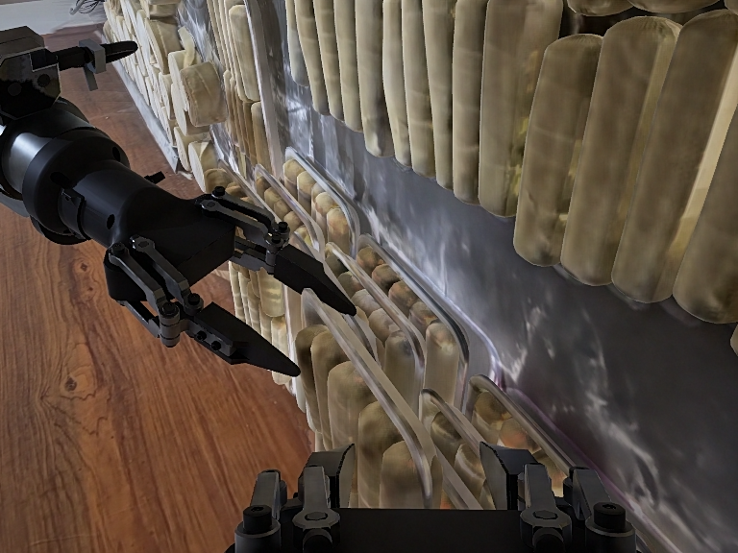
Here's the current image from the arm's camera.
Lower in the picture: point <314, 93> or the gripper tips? The gripper tips are lower in the picture.
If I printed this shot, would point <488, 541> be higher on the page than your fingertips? No.
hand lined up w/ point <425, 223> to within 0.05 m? no
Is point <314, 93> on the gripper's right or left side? Left, judging by the image.
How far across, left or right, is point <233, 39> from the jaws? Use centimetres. 16.4 cm to the left or so.
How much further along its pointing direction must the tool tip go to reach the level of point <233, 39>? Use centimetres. Approx. 25.7 cm.
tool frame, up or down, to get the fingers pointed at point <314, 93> You'd move up.
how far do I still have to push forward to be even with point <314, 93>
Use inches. About 6.0 in along the axis.
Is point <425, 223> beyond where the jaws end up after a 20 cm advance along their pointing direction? no
